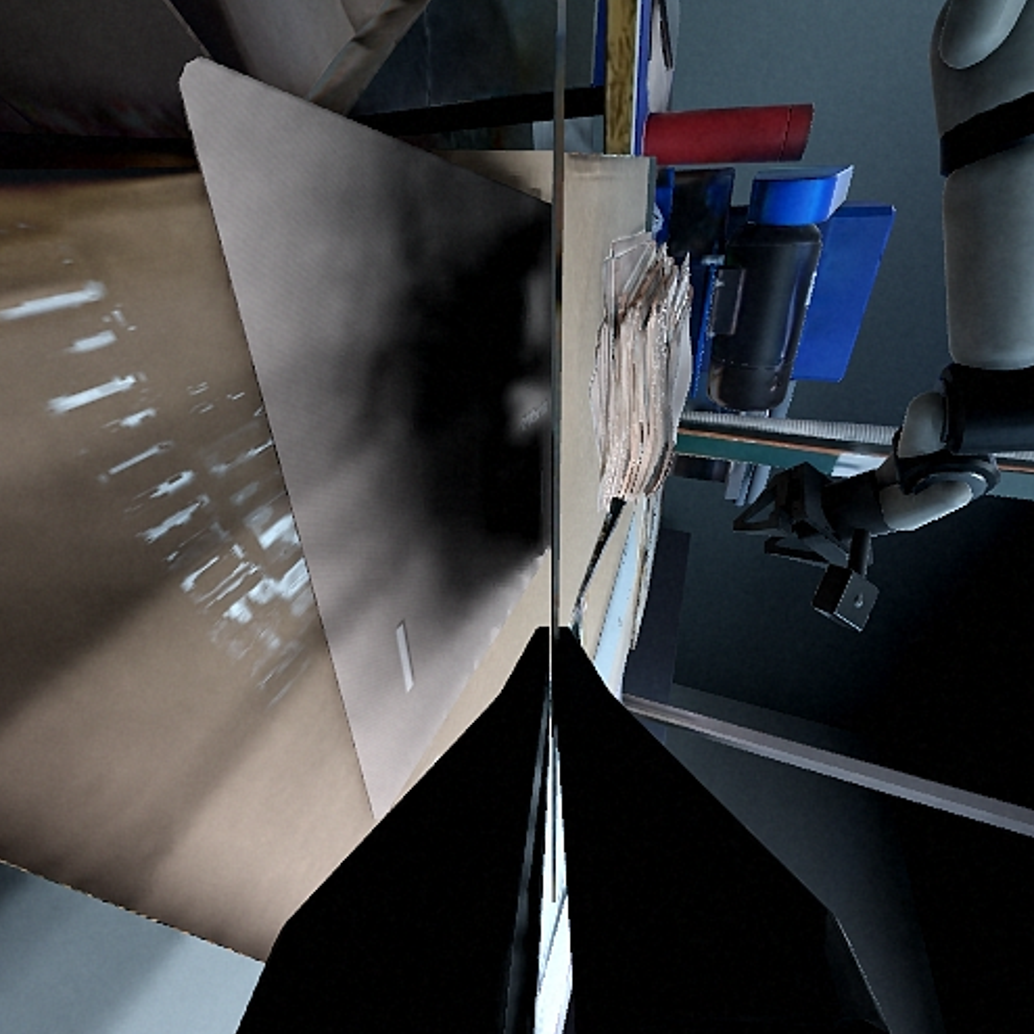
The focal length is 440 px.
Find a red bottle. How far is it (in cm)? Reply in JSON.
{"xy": [761, 138], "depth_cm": 60.2}
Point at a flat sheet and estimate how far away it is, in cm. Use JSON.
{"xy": [395, 464], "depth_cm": 13.9}
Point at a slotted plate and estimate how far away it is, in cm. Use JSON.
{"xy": [556, 602], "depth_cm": 9.0}
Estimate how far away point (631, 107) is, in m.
0.58
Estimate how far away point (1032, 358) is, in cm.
26.5
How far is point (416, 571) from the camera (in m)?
0.16
